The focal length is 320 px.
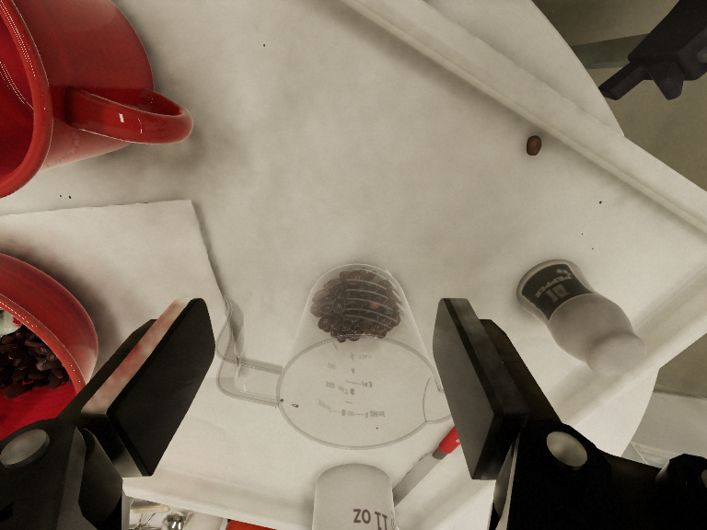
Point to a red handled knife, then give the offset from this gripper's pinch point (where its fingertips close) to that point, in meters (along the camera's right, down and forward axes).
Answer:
(444, 446), offset (0.093, 0.155, 0.204)

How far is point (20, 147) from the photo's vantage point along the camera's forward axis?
0.509ft

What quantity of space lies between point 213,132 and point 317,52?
0.07 meters

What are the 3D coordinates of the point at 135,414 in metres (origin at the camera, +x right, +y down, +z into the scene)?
(-0.041, 0.028, 0.062)

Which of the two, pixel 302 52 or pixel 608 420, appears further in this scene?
pixel 608 420

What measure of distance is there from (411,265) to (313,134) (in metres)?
0.10

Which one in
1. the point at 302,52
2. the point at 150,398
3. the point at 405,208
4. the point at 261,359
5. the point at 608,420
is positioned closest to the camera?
the point at 150,398

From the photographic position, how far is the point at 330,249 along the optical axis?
0.21 metres

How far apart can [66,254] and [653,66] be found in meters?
0.35

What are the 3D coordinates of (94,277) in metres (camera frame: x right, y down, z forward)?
(-0.175, 0.008, 0.219)

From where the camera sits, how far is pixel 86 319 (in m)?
0.22

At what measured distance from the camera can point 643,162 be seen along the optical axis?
166 millimetres

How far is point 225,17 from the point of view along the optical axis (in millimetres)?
155

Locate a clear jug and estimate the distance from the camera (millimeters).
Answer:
(336, 393), 206 millimeters

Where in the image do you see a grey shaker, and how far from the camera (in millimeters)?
(567, 289), 197 millimeters

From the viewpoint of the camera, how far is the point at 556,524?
1.60 inches

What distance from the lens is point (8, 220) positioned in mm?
199

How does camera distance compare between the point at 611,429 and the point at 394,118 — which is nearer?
the point at 394,118

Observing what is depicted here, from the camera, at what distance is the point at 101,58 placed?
0.13m

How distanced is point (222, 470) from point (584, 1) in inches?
43.66
